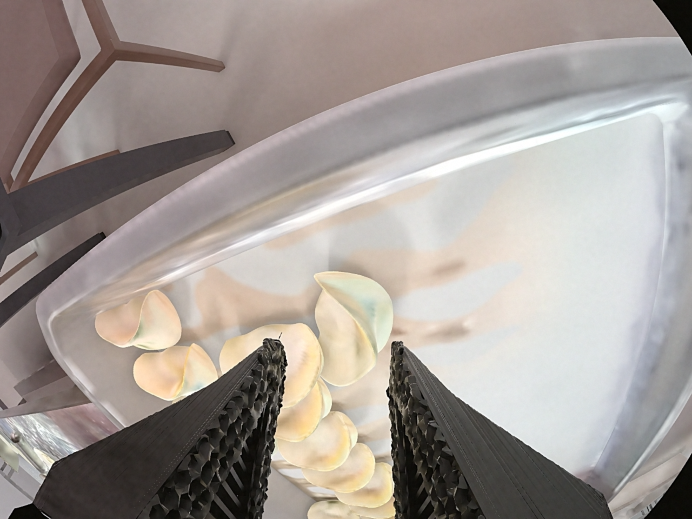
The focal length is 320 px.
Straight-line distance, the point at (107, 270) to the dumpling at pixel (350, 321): 3.5 inches.
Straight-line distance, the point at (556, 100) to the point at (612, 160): 3.0 inches.
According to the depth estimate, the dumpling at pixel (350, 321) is 4.6 inches from the camera.
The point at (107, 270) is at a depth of 3.3 inches.
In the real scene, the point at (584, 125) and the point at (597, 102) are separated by 0.9 inches, point to point.
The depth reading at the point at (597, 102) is 2.4 inches.
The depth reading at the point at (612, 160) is 3.8 inches.
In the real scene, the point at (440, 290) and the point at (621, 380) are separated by 7.1 inches, point to point.
